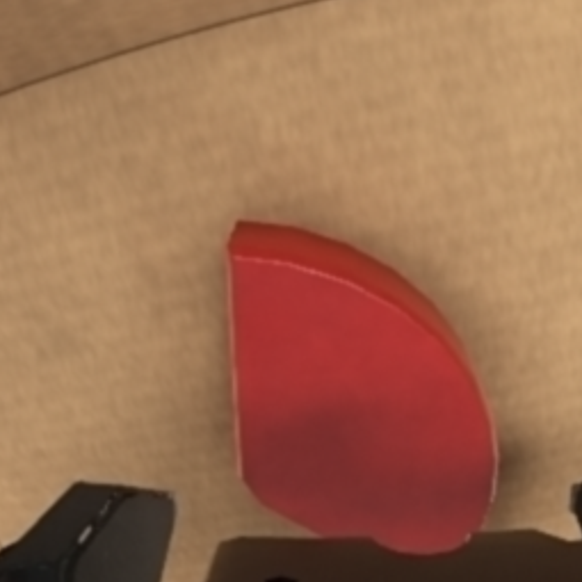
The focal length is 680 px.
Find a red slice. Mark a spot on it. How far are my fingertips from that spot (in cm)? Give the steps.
Where the fingertips would meet: pixel (379, 507), depth: about 11.6 cm
Red slice: pixel (322, 421), depth: about 12.3 cm
Forward = object depth - fingertip depth = 12.3 - 11.6 = 0.7 cm
Right of the fingertips: about -1.0 cm
Down from the fingertips: about -1.5 cm
Straight-line distance = sqrt(forward^2 + right^2 + down^2) = sqrt(0.7^2 + (-1.0)^2 + (-1.5)^2) = 1.9 cm
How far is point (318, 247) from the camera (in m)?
0.12
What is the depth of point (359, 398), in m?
0.12
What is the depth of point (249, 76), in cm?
11.5
